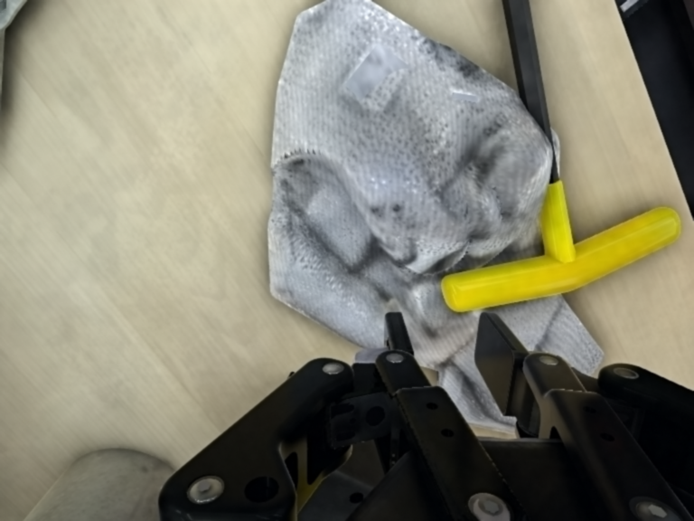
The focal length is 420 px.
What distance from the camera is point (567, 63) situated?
0.218 m

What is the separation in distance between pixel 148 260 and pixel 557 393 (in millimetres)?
231

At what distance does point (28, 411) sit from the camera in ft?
0.947

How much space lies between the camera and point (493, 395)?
145mm

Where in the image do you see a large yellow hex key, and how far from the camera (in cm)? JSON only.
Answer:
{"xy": [495, 284], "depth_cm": 21.8}

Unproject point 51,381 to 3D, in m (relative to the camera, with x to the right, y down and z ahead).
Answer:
(-0.196, 0.080, 0.281)

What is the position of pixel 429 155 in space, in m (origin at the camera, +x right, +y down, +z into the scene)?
(0.036, -0.046, 0.185)

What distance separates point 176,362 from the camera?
27.5 centimetres

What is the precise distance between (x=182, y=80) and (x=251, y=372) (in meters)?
0.177

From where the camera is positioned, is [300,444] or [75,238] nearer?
[300,444]

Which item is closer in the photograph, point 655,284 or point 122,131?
point 122,131

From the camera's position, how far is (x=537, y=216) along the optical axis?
0.220 meters

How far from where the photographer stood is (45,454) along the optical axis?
30.0 cm

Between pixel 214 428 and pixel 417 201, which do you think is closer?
pixel 417 201

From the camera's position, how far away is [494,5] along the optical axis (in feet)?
0.690

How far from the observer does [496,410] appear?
0.254 metres

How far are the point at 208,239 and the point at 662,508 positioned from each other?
0.231m

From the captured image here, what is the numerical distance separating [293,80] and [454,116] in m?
0.081
